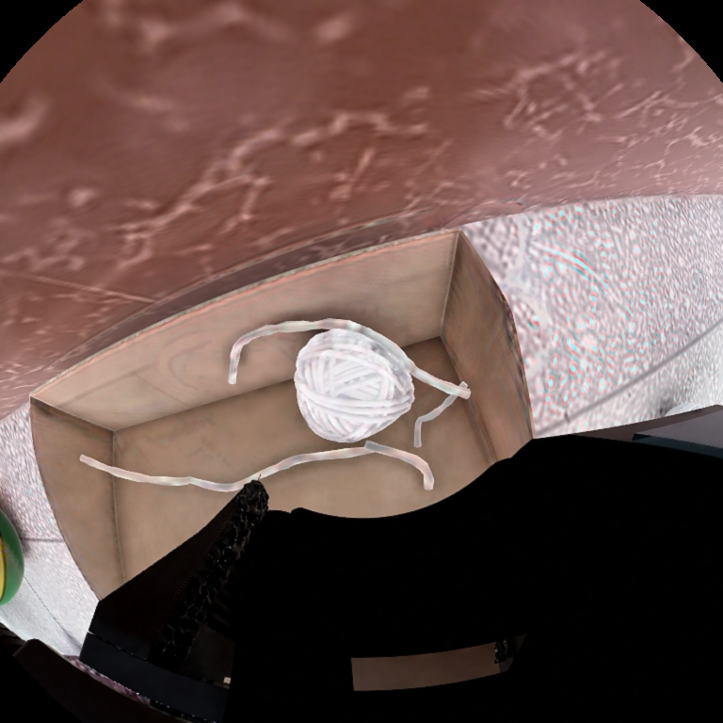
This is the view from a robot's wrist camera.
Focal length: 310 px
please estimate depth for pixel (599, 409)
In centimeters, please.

25.2 centimeters

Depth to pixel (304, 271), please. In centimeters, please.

14.6 centimeters

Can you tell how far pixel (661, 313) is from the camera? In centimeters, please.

24.6 centimeters

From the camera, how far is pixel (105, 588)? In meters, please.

0.153 meters

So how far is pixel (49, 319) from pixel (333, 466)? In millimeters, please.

202 millimeters

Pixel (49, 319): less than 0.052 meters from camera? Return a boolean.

False

